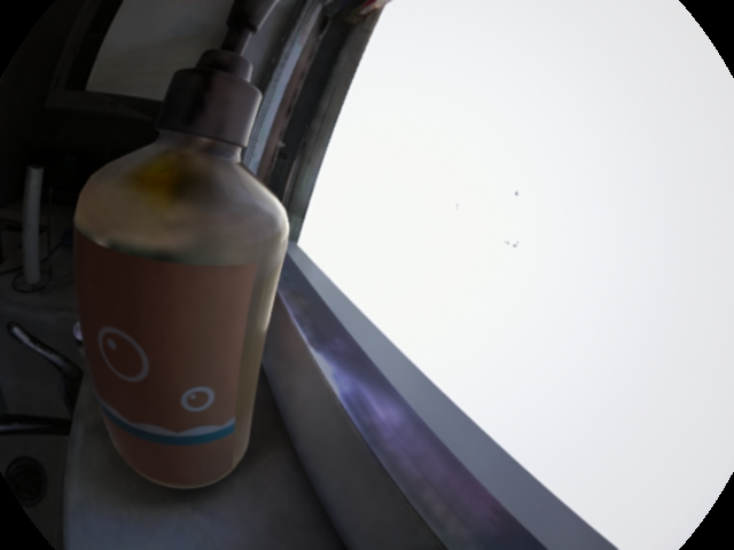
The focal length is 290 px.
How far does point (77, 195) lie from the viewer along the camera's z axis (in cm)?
81.9

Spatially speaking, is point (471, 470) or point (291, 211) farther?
point (291, 211)

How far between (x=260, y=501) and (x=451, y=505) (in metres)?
0.077

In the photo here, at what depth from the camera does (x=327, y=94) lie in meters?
0.426

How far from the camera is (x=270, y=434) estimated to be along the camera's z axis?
122mm

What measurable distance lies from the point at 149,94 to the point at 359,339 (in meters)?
0.623

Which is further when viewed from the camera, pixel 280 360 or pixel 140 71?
pixel 140 71

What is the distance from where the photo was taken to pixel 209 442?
0.228ft

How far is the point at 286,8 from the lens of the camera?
34.8 cm

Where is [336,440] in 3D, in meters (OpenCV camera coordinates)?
(-0.011, 0.059, 0.091)

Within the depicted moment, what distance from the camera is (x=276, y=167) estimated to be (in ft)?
1.534

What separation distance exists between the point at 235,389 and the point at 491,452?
0.168m

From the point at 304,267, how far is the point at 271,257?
315 millimetres

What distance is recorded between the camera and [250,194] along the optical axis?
0.062 m

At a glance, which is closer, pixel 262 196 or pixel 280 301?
pixel 262 196

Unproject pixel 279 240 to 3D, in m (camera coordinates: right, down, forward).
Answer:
(-0.022, -0.009, 0.070)

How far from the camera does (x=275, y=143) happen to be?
0.448 meters
